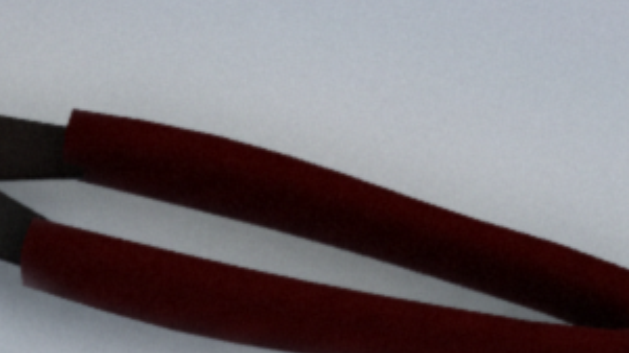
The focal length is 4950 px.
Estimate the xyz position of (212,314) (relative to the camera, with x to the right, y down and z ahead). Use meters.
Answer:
(-0.011, 0.015, 0.548)

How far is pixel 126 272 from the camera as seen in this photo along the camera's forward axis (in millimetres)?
547

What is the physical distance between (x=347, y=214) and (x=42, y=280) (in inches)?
1.37

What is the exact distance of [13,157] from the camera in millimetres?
561

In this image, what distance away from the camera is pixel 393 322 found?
1.784ft

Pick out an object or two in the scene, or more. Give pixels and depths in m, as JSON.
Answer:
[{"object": "red handled thread snips", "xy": [184, 303], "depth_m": 0.547}]

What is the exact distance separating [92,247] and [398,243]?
1.35 inches

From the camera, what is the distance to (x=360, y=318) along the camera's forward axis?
544 millimetres

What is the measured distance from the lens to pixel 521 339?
0.542 m

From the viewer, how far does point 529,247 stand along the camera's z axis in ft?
1.800

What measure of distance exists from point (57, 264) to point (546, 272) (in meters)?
0.054

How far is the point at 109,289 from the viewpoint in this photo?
549 mm

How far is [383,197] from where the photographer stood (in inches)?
21.72

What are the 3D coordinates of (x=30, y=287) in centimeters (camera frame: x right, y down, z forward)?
(-3.2, 1.2, 55.5)
